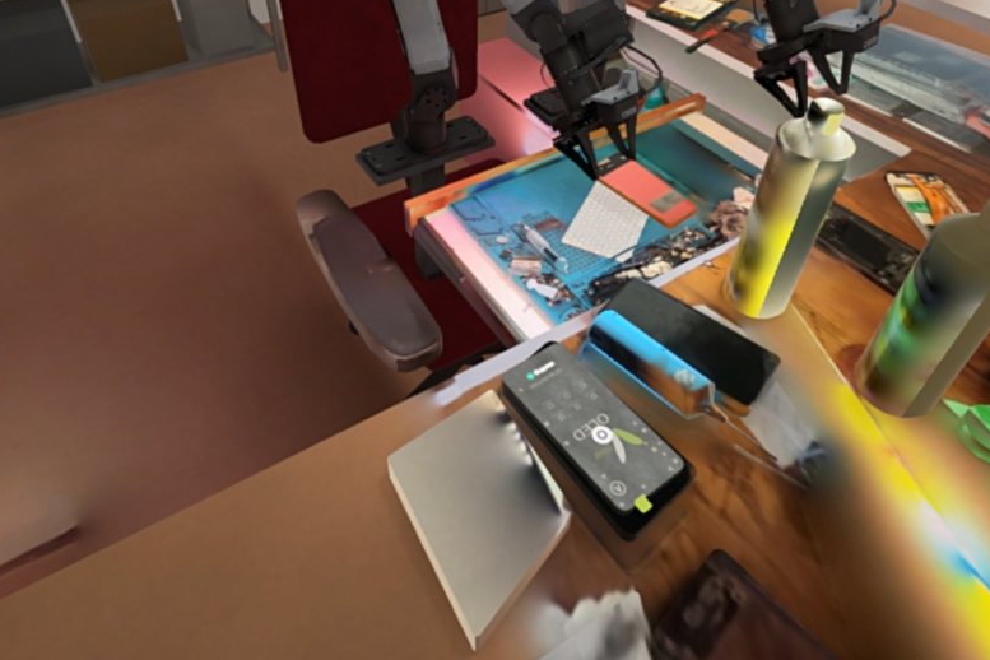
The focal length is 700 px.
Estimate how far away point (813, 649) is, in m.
0.486
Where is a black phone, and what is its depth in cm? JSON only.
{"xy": [674, 489], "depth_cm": 57.3}
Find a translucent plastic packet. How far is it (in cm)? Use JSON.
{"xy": [949, 107], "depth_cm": 101.2}
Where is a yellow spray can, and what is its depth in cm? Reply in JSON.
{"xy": [814, 171], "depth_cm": 60.2}
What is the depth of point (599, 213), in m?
1.005
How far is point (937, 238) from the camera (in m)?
0.546
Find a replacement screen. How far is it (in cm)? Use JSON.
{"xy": [633, 470], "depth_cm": 57.6}
